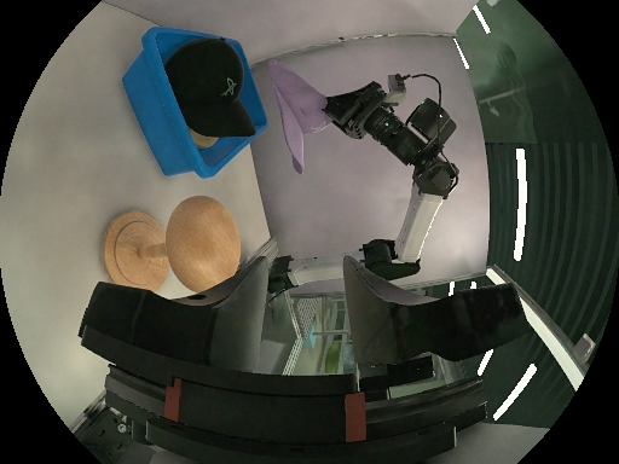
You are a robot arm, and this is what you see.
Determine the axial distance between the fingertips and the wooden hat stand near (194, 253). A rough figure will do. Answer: 3 cm
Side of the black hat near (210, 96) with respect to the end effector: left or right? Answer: left
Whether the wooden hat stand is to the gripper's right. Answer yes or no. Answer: no
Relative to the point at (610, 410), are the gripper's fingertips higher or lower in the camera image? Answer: higher
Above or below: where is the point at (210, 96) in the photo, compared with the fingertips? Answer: above
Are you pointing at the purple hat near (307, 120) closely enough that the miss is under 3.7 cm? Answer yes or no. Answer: yes
